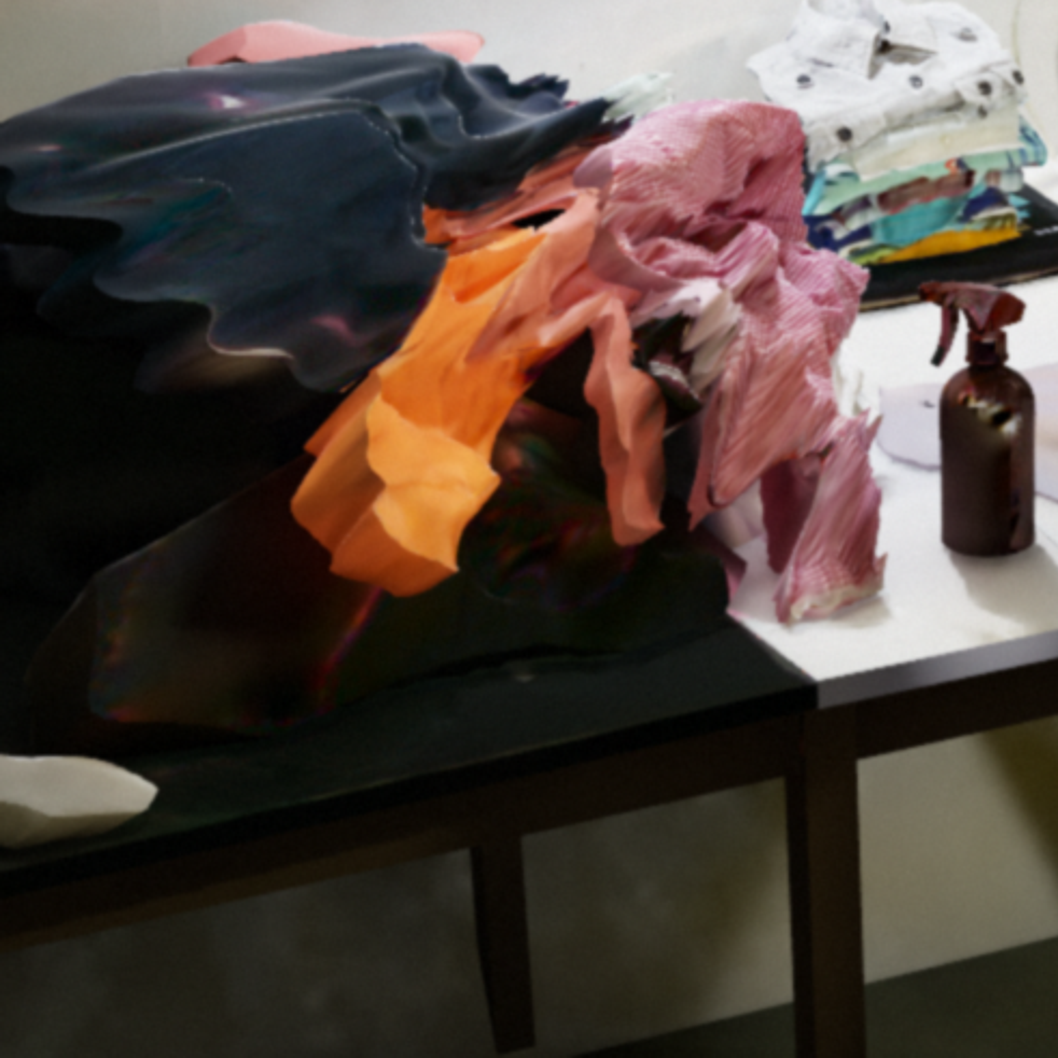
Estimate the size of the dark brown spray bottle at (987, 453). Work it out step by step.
Physical size: about 14.4 cm
Endpoints: (987, 366), (987, 557)
Apparent size = 557 - 366 = 191 px
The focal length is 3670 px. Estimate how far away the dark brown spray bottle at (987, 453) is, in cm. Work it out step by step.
Depth = focal length * physical size / apparent size = 3670 * 14.4 / 191 = 276.7 cm
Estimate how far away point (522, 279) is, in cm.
271.1
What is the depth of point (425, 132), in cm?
280.2
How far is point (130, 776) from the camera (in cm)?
242.3
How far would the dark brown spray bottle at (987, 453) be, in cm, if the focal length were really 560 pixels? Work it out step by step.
Depth = focal length * physical size / apparent size = 560 * 14.4 / 191 = 42.2 cm
